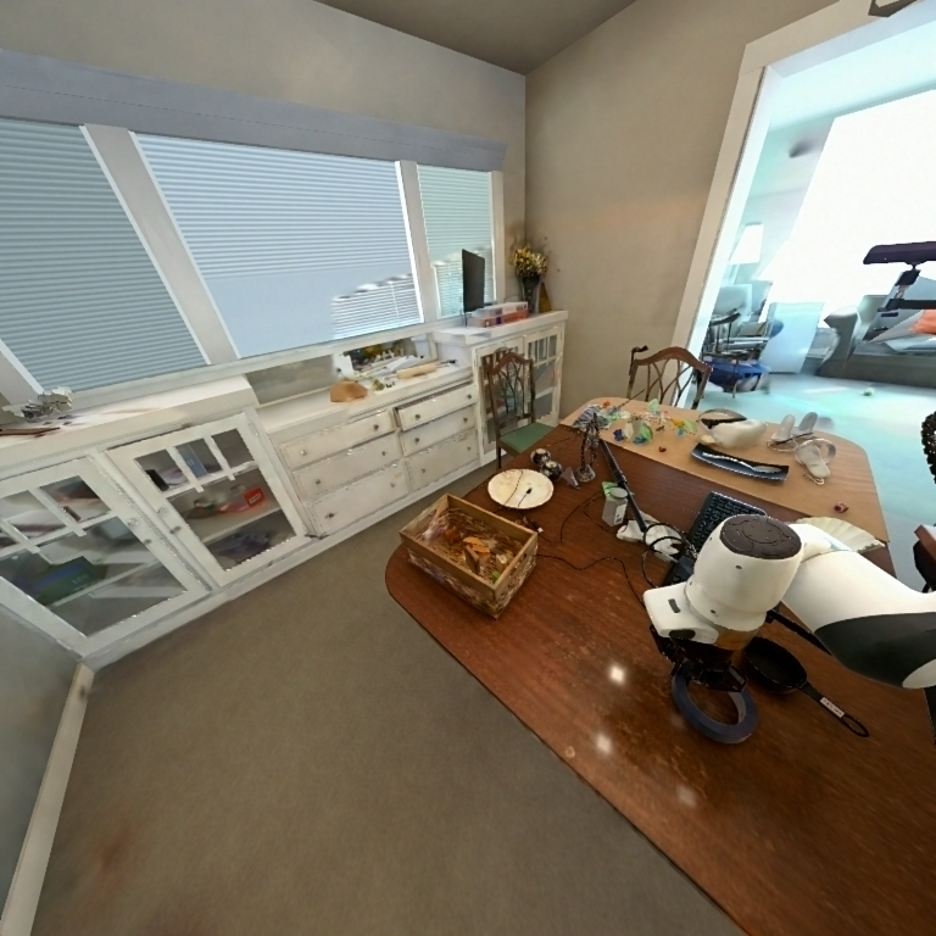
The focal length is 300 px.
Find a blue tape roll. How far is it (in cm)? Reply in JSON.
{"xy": [709, 725], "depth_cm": 47.3}
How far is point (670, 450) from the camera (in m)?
1.20
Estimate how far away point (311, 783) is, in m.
1.05
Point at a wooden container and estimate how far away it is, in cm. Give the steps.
Location: (436, 562)
Endpoints: (421, 513), (523, 581)
Apparent size = √((523 − 421)² + (581 − 513)²) = 123 px
True size ≈ 32.3 cm
Depth = focal length × true size / apparent size = 300 × 32.3 / 123 = 78.8 cm
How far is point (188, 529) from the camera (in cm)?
149.3
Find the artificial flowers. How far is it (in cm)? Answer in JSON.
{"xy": [636, 419], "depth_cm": 131.4}
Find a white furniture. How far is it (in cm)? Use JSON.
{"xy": [434, 457], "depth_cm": 231.2}
